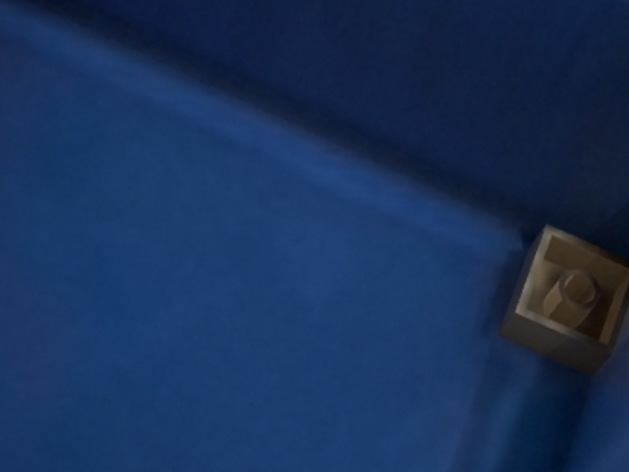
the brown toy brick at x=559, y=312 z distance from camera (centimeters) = 44
